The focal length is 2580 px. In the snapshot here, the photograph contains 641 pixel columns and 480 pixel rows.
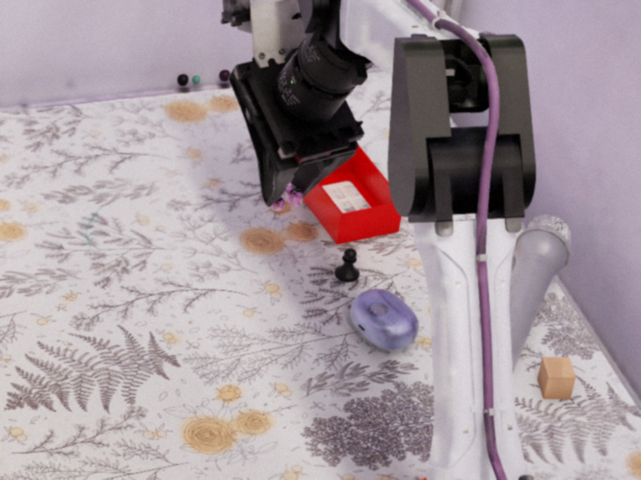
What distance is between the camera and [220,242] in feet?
7.524

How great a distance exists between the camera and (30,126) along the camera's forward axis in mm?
2394

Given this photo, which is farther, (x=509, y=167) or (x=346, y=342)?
(x=346, y=342)

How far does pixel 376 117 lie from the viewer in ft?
8.126

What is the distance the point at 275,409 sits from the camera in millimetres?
2126

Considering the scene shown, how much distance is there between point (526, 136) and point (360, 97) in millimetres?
683

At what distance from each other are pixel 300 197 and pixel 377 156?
0.210m

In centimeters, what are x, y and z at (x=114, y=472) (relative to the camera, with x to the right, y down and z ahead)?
(-16.3, 18.4, 204.2)

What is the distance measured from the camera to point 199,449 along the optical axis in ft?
6.810

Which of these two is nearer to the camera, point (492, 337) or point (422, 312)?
point (492, 337)

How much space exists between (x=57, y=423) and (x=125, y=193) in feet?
1.045

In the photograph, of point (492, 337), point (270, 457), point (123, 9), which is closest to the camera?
point (492, 337)

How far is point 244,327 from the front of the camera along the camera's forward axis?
2204mm

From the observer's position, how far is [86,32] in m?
2.424

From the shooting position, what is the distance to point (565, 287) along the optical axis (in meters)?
2.384

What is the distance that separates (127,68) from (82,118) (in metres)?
0.083

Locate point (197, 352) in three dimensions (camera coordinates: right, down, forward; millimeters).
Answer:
(-103, 95, 2170)

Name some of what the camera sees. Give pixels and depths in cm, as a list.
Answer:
- black chess pawn (344, 269): 226.9 cm
- purple charging case (394, 333): 218.6 cm
- tan block (556, 380): 216.7 cm
